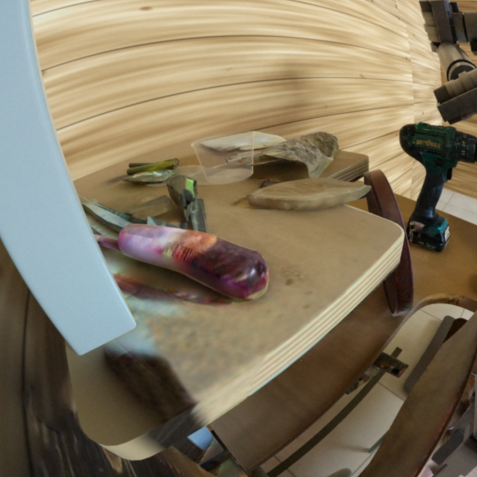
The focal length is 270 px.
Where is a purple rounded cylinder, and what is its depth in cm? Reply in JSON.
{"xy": [234, 266], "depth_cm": 12.1}
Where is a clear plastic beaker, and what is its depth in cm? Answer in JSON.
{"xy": [226, 168], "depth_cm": 26.9}
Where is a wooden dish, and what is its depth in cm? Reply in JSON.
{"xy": [300, 199], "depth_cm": 19.5}
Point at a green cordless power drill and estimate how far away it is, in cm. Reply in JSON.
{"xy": [426, 231], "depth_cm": 37.0}
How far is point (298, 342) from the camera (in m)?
0.108
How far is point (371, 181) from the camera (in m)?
0.241
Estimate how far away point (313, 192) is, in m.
0.203
